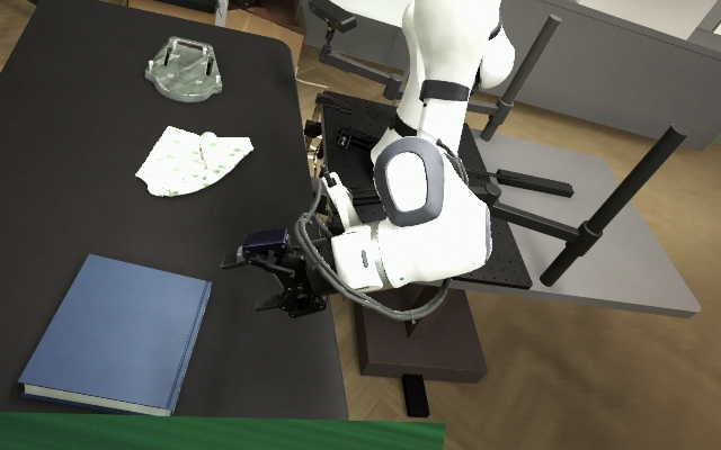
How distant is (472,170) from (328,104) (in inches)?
17.17

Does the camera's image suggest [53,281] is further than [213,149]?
No

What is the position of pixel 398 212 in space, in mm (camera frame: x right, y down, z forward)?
(44, -15, 615)

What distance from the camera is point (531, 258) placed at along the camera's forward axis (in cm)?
129.5

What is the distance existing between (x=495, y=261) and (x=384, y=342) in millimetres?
693

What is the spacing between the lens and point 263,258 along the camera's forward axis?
0.692 m

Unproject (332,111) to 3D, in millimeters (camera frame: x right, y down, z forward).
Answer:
(-77, -314, 1454)

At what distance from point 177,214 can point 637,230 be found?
4.208 ft

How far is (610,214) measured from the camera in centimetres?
107.6

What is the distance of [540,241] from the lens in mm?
1356

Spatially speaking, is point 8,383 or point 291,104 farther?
point 291,104

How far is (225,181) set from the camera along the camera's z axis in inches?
45.49

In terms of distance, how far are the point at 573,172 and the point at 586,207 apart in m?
0.171

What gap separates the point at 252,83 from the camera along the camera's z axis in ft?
4.800

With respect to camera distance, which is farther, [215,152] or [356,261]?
[215,152]

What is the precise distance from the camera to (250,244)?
65.6cm

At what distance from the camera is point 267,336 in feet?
3.006
